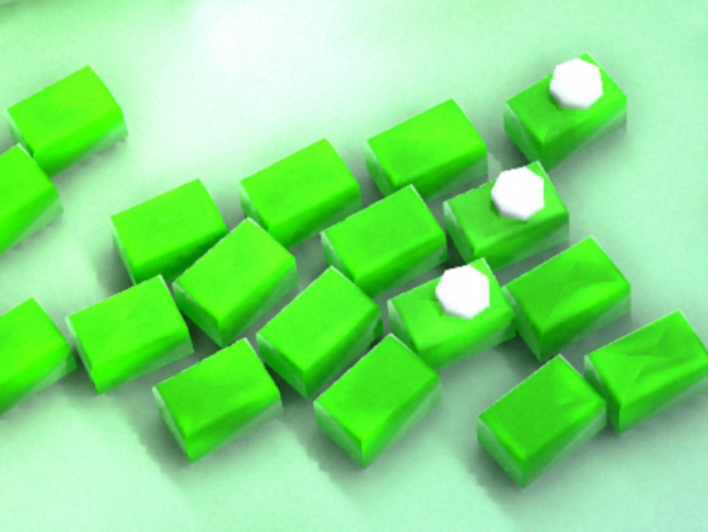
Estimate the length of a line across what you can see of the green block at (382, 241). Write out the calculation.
Real span ≈ 1.2 cm
Endpoints: (365, 208), (404, 283)
Span in the image = √((404 − 365)² + (283 − 208)²) = 85 px
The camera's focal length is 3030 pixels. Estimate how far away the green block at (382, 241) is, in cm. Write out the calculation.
Distance = focal length × real span / span in the image = 3030 × 1.2 / 85 = 42.8 cm
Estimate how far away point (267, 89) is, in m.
0.424
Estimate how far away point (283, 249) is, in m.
0.402
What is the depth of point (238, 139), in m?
0.420
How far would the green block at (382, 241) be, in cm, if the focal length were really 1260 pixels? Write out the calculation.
Distance = focal length × real span / span in the image = 1260 × 1.2 / 85 = 17.8 cm
